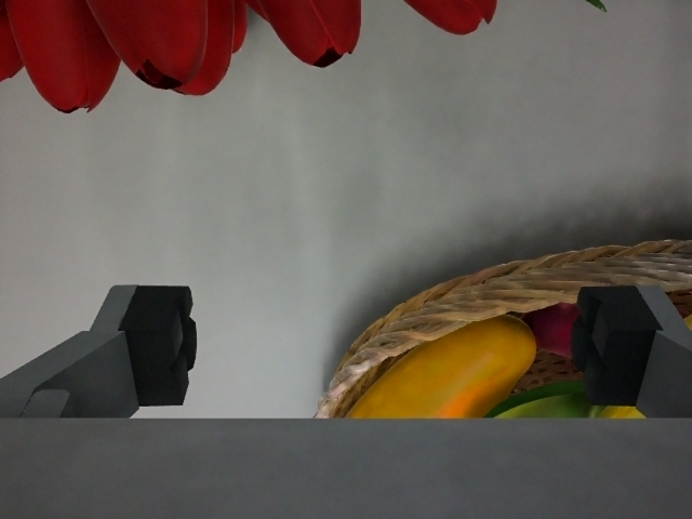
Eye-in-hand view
How far is the point at (571,31) from me, looking through this camera? No need to be exact.
Answer:
~29 centimetres.
Estimate how far from the lens the point at (561,373) is. No need to be exact.
Answer:
~38 centimetres.
Distance from the point at (522,100) to the point at (561,373)? No need to be exact.
Answer:
~15 centimetres.
Tell me the distance between the camera and the point at (2,157). No need to be exact.
Answer:
~33 centimetres.
